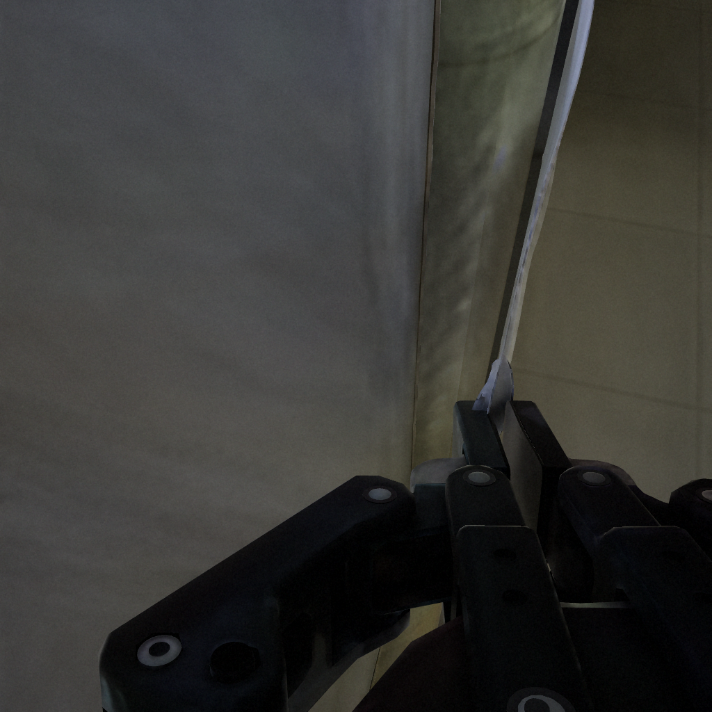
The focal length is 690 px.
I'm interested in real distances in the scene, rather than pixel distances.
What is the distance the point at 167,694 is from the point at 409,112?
0.088m

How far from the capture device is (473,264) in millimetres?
146

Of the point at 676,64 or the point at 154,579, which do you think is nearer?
the point at 154,579

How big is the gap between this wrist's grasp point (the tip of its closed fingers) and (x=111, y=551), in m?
0.134

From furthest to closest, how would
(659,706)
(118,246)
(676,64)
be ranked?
(676,64) → (118,246) → (659,706)

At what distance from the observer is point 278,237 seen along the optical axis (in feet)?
0.432

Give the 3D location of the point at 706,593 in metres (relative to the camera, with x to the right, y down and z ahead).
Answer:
(0.044, 0.030, 0.088)

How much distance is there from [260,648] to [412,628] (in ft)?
0.588

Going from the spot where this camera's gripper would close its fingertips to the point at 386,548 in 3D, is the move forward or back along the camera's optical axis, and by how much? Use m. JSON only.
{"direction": "back", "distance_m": 0.055}

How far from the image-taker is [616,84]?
0.446 m

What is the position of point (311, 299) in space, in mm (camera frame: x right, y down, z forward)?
(-9, -12, 146)

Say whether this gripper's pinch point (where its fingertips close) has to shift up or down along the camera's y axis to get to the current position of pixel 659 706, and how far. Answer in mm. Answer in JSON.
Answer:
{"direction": "down", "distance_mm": 20}

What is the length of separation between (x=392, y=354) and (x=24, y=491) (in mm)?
137

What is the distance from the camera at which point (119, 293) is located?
0.155m

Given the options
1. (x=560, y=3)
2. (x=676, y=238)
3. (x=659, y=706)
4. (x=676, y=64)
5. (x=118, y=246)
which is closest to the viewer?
(x=659, y=706)

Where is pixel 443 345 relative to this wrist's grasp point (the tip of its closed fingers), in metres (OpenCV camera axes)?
(-0.012, -0.023, -0.003)

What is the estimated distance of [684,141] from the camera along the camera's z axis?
1.359ft

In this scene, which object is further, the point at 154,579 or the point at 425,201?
the point at 154,579

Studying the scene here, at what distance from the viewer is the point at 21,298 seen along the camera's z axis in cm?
16.4

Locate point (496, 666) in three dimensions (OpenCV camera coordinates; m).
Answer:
(0.015, 0.034, 0.076)

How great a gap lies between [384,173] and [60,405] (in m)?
0.138

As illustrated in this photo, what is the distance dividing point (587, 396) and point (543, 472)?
19.9 cm

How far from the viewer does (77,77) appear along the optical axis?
10.9cm

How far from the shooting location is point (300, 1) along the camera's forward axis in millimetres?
93

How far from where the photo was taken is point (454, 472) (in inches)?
5.00

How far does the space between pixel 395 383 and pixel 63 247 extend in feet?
0.268

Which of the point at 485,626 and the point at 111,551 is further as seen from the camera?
the point at 111,551
